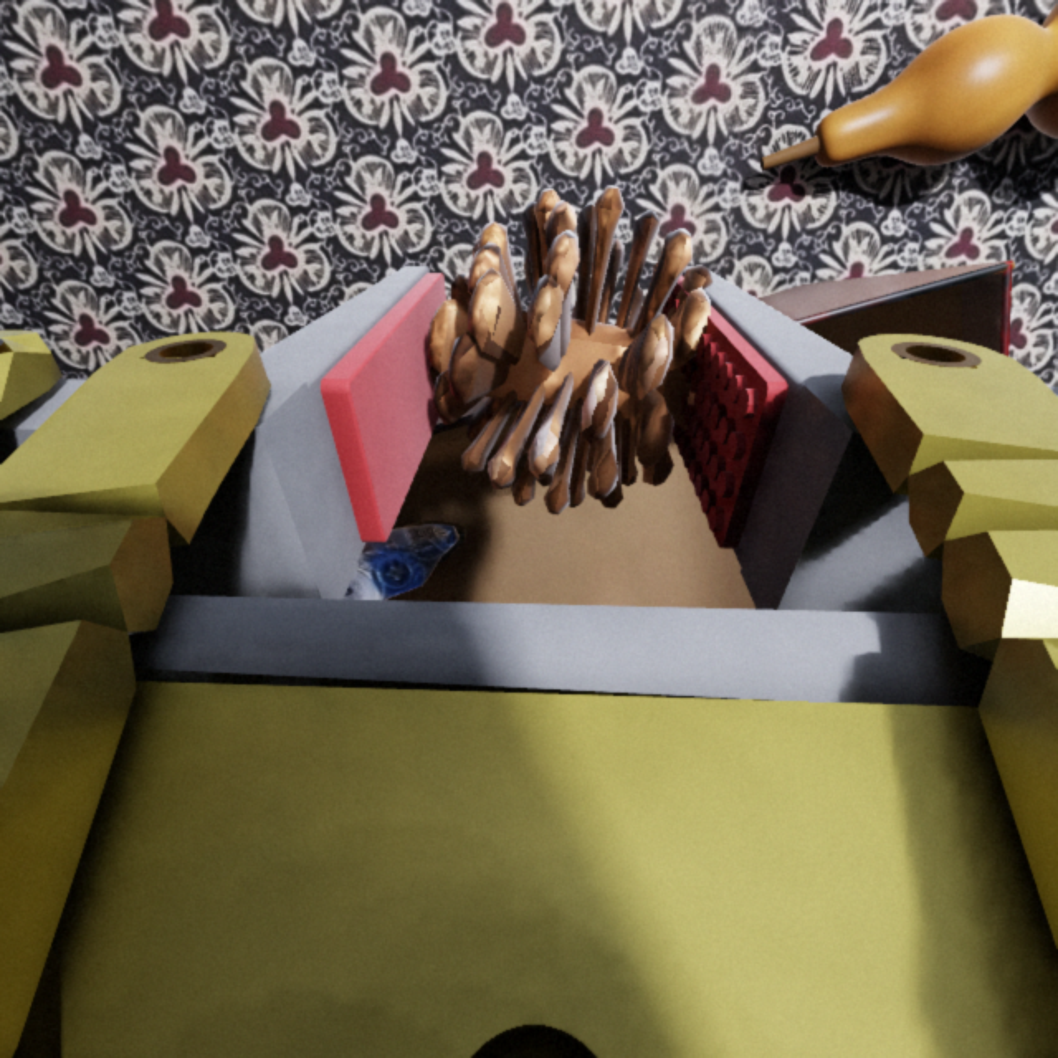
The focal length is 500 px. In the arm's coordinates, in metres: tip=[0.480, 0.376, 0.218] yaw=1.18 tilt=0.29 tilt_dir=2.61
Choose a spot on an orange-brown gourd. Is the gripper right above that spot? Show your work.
Orange-brown gourd: at (948, 109)
Spot straight below the gripper: (537, 333)
Gap right in the picture ≈ 0.144 m
Gap up in the picture ≈ 0.076 m
Picture right, in the arm's axes = (cos(yaw), sin(yaw)) = (cos(1.18), sin(1.18)) = (0.381, 0.925)
Picture up, in the arm's axes = (-sin(yaw), cos(yaw)) = (-0.925, 0.381)
Move = gap right × picture right + gap up × picture up = 0.144 × (0.381, 0.925) + 0.076 × (-0.925, 0.381) = (-0.015, 0.162) m
Goal = tip + move = (0.480, 0.376) + (-0.015, 0.162) = (0.465, 0.538) m
Distance to move = √((-0.015)² + 0.162²) = 0.163 m
Lined up (within 0.02 m)? 0.163 ≥ 0.02, so no
